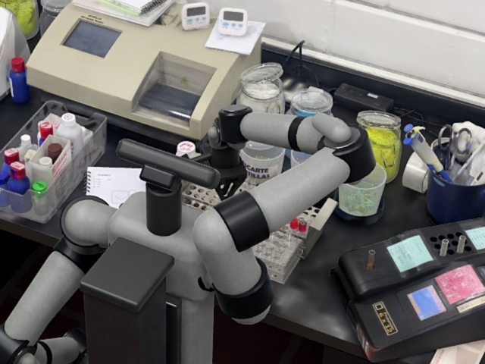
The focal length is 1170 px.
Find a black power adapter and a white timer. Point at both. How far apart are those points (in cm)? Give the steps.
Black power adapter: at (344, 97), depth ≈ 275.7 cm
White timer: at (233, 17), depth ≈ 263.2 cm
Difference across the image ≈ 31.3 cm
Depth difference = 275.7 - 263.2 = 12.5 cm
Distance = sqrt(difference across the image^2 + depth difference^2) = sqrt(31.3^2 + 12.5^2) = 33.7 cm
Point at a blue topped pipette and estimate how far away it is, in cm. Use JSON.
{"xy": [415, 141], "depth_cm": 234.8}
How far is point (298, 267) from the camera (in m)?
2.354
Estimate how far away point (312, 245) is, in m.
2.395
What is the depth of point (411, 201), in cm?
252.2
